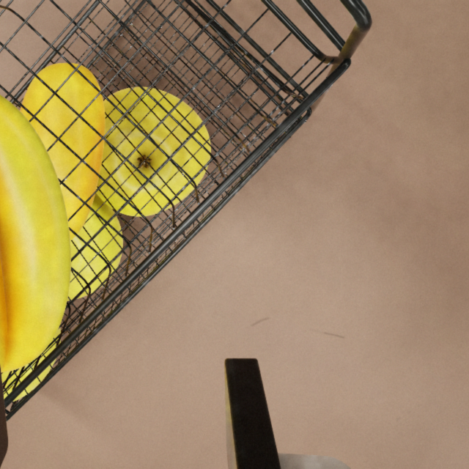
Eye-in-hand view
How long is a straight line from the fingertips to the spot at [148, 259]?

Close to 94mm.

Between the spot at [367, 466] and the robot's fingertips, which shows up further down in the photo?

The spot at [367, 466] is further down in the photo.

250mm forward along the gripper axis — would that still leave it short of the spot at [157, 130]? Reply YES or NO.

YES

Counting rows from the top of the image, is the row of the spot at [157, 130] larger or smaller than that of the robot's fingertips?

The row number is smaller for the spot at [157, 130].

